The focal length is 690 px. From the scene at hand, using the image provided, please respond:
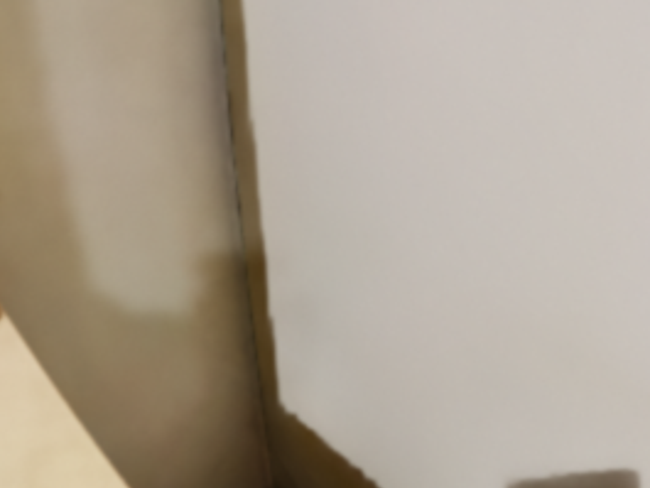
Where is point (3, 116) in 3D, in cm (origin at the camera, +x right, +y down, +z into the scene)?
(-30.3, -13.1, 60.9)

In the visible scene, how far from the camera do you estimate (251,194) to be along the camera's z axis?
79.2 centimetres

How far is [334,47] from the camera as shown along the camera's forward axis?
0.589 metres

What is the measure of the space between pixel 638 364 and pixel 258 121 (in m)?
0.455

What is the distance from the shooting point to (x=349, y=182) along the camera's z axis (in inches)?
25.16

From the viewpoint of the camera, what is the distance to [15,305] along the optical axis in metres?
0.686

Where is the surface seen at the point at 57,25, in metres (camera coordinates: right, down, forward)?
(-0.252, -0.215, 0.611)

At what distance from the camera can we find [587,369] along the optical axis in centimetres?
48.0

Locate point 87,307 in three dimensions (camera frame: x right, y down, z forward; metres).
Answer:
(-0.267, 0.065, 0.746)

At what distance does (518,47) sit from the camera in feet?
1.446

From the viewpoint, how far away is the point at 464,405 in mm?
612

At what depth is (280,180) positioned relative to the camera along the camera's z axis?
0.732 metres

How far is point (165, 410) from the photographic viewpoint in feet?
2.871
